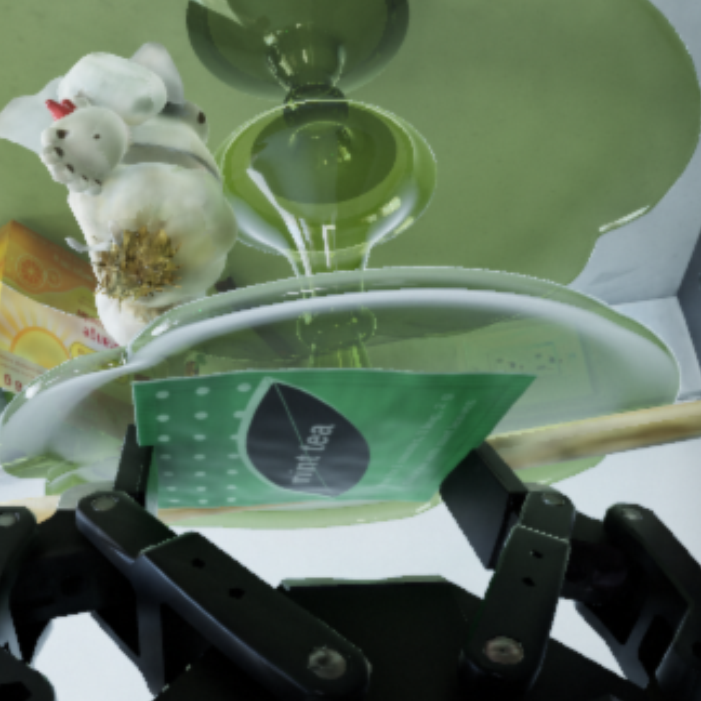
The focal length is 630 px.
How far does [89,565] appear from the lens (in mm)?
104

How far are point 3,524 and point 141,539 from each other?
0.087ft

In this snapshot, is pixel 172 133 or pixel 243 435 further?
pixel 172 133

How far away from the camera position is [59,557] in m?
0.100

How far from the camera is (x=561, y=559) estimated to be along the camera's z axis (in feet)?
0.336

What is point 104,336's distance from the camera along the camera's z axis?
1.482 ft

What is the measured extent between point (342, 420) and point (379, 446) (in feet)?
0.055

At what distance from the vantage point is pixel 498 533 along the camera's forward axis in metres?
0.139

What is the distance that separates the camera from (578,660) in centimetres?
8.9

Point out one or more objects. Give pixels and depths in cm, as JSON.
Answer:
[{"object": "mint tea sachet", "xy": [278, 431], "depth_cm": 13.8}, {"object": "white garlic bulb", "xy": [163, 249], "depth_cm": 18.2}]

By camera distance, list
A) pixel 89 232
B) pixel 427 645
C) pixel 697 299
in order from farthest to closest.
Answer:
1. pixel 697 299
2. pixel 89 232
3. pixel 427 645

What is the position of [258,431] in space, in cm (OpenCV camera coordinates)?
(-2.0, 1.8, 13.7)

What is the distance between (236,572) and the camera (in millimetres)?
88

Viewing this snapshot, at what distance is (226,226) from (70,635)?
0.604m

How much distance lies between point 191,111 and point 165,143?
30mm

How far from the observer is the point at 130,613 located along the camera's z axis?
4.32 inches

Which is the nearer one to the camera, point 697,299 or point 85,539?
point 85,539

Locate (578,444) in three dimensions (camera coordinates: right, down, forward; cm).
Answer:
(6.8, 2.5, 17.8)
